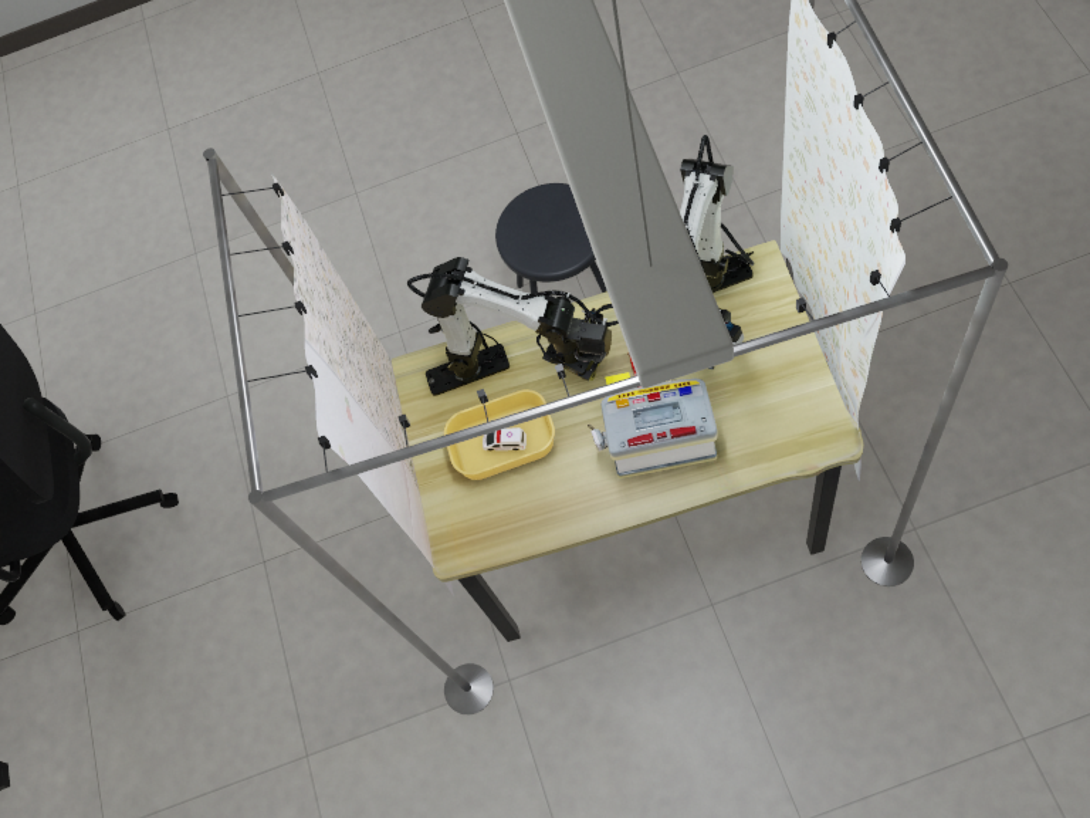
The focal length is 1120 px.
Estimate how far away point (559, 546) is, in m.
2.474
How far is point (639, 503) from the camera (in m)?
2.487
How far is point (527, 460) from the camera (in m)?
2.548
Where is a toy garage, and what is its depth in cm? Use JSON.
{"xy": [656, 436], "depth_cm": 237.2}
